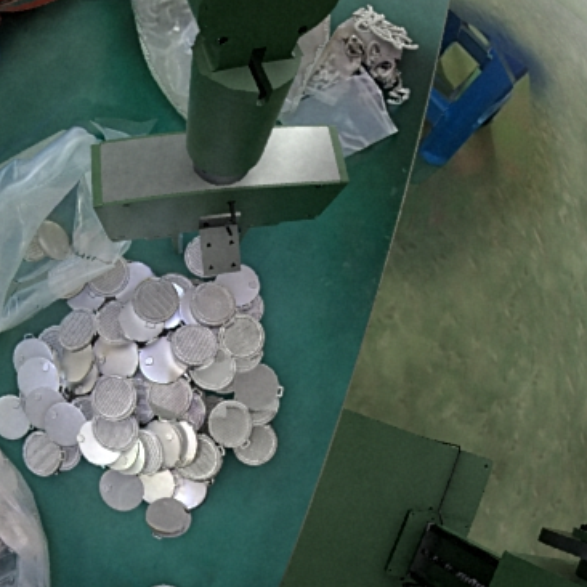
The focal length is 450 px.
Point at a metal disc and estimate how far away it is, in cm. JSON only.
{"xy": [254, 454], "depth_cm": 39.9}
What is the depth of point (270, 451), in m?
0.403
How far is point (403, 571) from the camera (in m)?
0.926
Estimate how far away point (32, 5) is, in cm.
38.1
